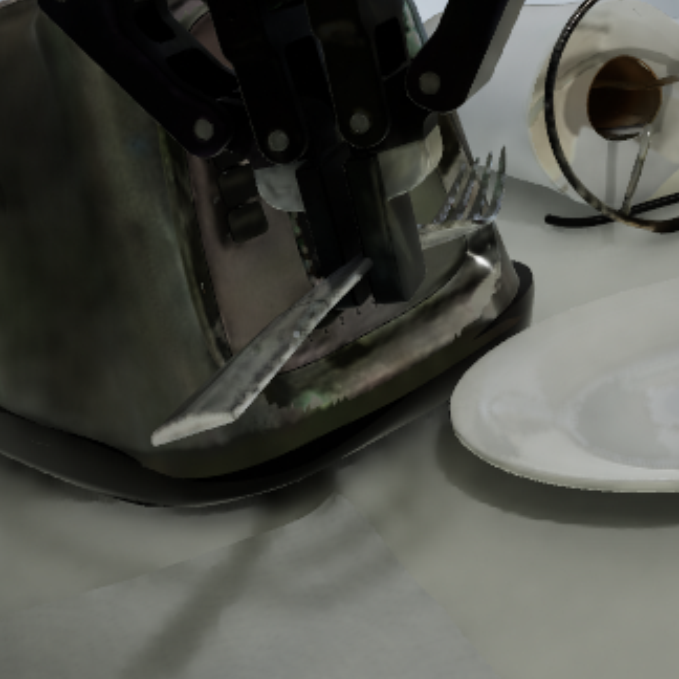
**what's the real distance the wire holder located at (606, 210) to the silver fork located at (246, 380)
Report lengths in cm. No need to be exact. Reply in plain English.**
The Euclidean distance from the wire holder located at (606, 210) to the silver fork located at (246, 380) measures 39 cm.

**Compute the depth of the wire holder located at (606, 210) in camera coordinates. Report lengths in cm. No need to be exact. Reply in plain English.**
The camera depth at the wire holder located at (606, 210) is 58 cm.

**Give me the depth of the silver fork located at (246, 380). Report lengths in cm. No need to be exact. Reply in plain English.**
Looking through the camera, the silver fork located at (246, 380) is about 22 cm away.

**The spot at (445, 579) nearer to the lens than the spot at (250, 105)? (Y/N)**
N

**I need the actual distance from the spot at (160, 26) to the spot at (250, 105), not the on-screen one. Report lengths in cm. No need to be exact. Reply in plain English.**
The direct distance between the spot at (160, 26) and the spot at (250, 105) works out to 4 cm.

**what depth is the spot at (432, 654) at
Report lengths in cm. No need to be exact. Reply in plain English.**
The spot at (432, 654) appears at a camera distance of 30 cm.

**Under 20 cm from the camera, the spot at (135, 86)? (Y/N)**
N

